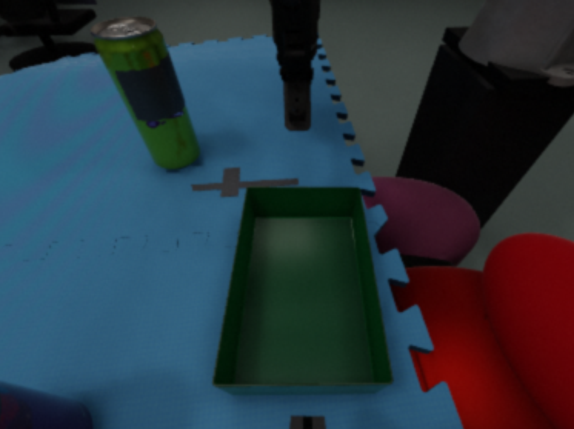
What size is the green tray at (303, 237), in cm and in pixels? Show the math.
Actual span ~ 16.8 cm
Edges: (303, 186), (303, 395)
Span in pixels = 395 - 186 = 209 px
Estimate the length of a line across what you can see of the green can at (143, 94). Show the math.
Actual span ~ 5.6 cm
Edges: (124, 104), (176, 78)
Span in pixels = sqrt((176 - 124)**2 + (104 - 78)**2) = 58 px
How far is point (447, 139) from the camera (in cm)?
42.1
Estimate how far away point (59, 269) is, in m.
0.256
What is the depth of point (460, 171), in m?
0.434
